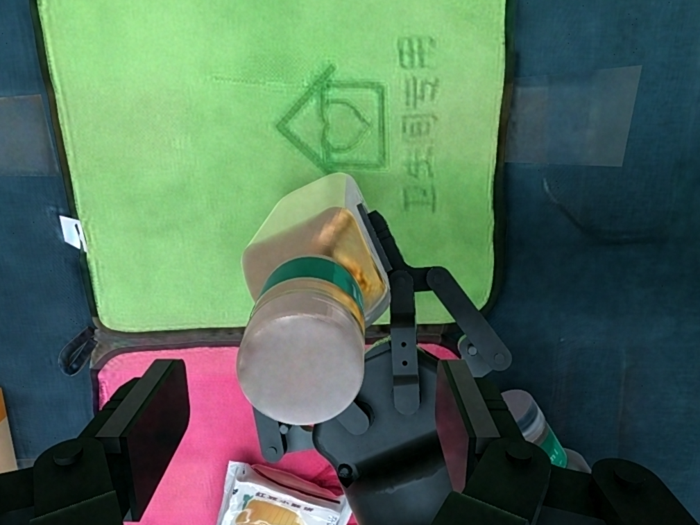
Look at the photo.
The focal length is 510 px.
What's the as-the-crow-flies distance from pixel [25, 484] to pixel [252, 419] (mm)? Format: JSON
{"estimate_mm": 312}
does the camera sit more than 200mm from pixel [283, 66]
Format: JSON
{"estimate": true}
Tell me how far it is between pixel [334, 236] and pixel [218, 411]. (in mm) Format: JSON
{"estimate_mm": 244}
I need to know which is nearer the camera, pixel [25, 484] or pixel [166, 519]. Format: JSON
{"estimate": "pixel [25, 484]"}
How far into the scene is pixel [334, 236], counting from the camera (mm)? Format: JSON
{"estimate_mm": 212}
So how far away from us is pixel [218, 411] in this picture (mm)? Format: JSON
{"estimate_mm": 397}
